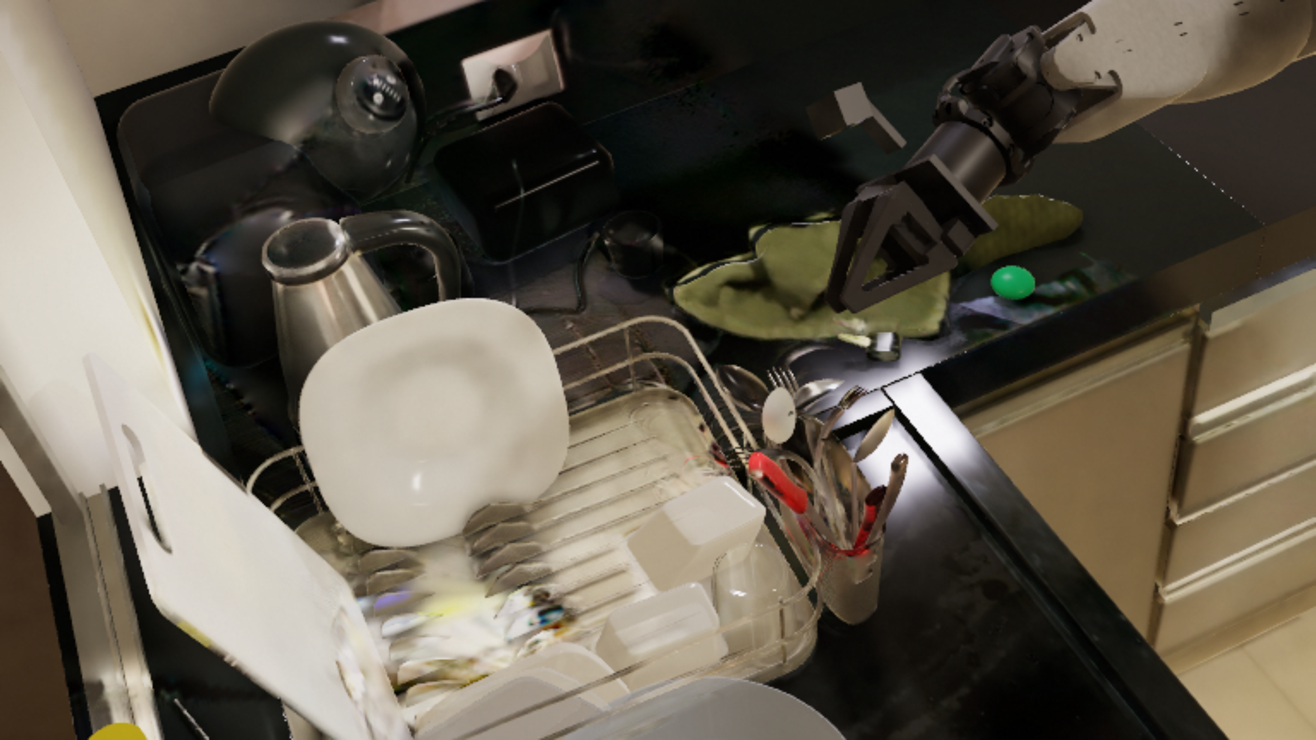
Give me the direct distance from the black sandwich toaster at (501, 185) to the white plate at (391, 453). Answer in a sentence.

From the black sandwich toaster at (501, 185) to the white plate at (391, 453) it is 0.41 meters.

I need the width of the black sandwich toaster at (501, 185). Answer in a sentence.

To fit around the black sandwich toaster at (501, 185), the fingers should spread 0.19 meters.

The black sandwich toaster at (501, 185) vs the white cutting board at (287, 644), which is nearer the lens? Answer in a sentence.

Looking at the black sandwich toaster at (501, 185) and the white cutting board at (287, 644), the camera sits closer to the white cutting board.

Could you estimate how far the white plate at (391, 453) is from the camera? Answer in a sentence.

From the viewpoint of this photo, the white plate at (391, 453) is 1.37 meters away.

